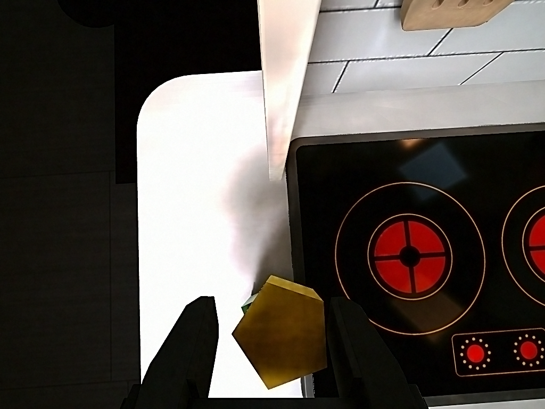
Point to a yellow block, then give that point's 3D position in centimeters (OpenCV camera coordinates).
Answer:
(292, 330), at (0.8, 5.1, 10.1)

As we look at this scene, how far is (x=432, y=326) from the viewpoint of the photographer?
174 millimetres

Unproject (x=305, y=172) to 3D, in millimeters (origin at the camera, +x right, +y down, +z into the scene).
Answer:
(24, -23, 184)

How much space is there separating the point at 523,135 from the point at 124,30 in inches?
40.18

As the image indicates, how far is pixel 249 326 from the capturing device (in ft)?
0.334

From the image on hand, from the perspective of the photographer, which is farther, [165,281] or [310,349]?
[165,281]

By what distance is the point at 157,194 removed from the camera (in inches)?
7.30

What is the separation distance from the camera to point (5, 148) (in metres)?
0.757

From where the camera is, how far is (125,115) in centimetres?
76.1

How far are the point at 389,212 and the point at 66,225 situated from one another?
0.891 metres

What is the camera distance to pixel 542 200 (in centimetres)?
18.2

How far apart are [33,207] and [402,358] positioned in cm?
98.7

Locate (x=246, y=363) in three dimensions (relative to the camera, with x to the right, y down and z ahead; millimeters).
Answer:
(-18, 111, 174)

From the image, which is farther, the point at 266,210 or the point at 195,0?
the point at 195,0

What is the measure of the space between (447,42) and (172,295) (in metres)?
0.239

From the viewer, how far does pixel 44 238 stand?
73.2 cm

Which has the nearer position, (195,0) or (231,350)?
(231,350)

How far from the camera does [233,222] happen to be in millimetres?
184
